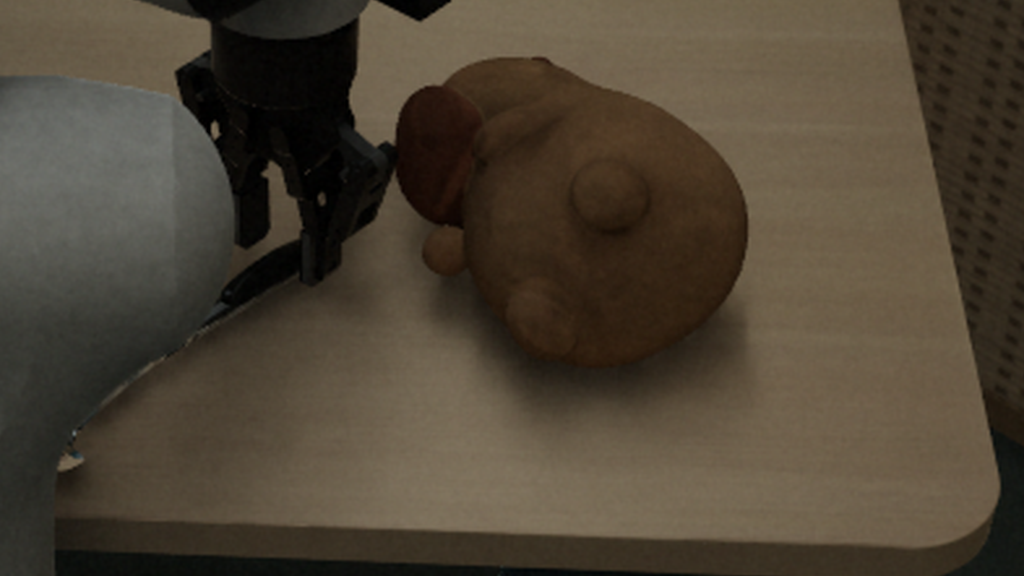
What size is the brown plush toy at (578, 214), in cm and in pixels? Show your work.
Real span ≈ 19.4 cm
Endpoints: (430, 86), (704, 323)
Span in pixels = √((704 − 430)² + (323 − 86)²) = 362 px
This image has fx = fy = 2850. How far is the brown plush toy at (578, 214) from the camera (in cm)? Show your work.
Distance from the camera = focal length × real span ÷ span in pixels = 2850 × 19.4 ÷ 362 = 152.7 cm
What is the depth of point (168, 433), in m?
1.451
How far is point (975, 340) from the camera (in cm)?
239.0
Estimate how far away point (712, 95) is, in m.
1.657
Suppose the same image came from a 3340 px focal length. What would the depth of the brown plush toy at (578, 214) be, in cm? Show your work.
Distance from the camera = focal length × real span ÷ span in pixels = 3340 × 19.4 ÷ 362 = 179.0 cm
